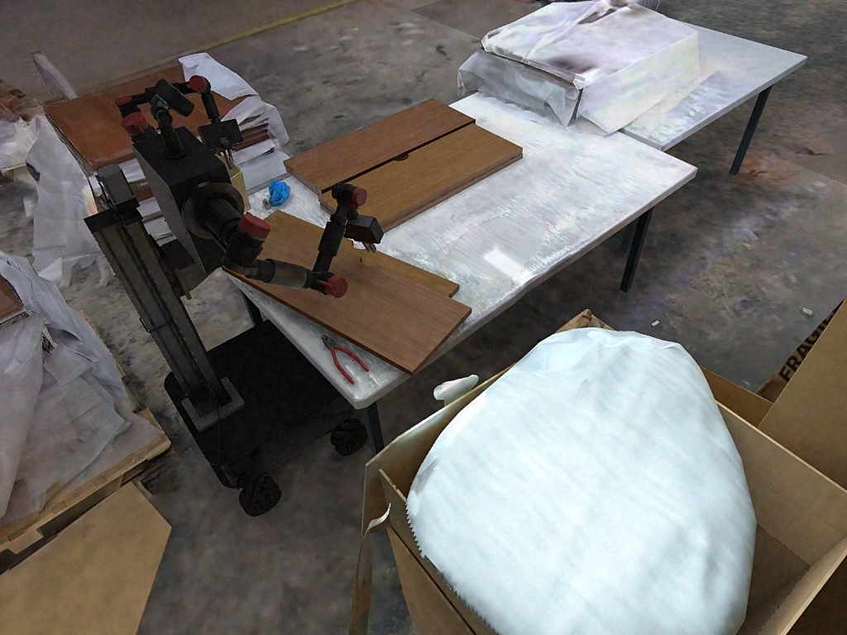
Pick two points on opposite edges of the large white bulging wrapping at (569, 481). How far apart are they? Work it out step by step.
Actual size ≈ 65.0 cm
Opposite edges: (412, 481), (746, 481)
Size in pixels = 746 - 412 = 334 px
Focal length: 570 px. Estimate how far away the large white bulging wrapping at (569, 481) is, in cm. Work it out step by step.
Distance = focal length × actual size / size in pixels = 570 × 65.0 / 334 = 110.9 cm
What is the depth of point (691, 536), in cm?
101.0
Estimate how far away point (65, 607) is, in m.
1.985
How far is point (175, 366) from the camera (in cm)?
192.9
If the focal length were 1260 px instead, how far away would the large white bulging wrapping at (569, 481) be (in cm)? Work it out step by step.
Distance = focal length × actual size / size in pixels = 1260 × 65.0 / 334 = 245.2 cm
